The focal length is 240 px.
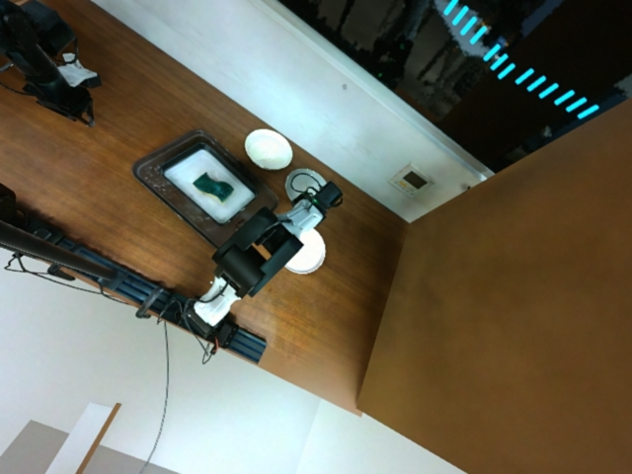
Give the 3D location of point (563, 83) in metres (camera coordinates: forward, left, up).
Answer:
(0.578, -0.599, 0.372)

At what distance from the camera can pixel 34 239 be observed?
13.13 inches

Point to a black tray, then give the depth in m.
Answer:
[203,161], 0.833 m

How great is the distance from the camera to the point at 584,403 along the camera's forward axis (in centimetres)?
34.3

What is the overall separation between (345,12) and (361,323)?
3.128ft

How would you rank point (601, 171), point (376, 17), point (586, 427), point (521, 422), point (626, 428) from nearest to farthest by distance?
point (626, 428)
point (586, 427)
point (521, 422)
point (601, 171)
point (376, 17)

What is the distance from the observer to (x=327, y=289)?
868 millimetres

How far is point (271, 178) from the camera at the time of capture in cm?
93.0

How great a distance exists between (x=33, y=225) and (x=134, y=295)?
11.11 inches

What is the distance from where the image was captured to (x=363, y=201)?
1.074 meters

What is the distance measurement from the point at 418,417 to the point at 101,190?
1040 mm

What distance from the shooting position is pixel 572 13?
49.2cm

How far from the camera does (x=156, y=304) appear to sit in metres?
0.646

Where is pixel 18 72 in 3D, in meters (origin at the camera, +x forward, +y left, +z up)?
(0.716, 0.892, 0.493)

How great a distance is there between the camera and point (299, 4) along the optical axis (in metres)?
0.667

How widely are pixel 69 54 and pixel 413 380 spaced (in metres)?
1.150

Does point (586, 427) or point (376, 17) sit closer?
point (586, 427)
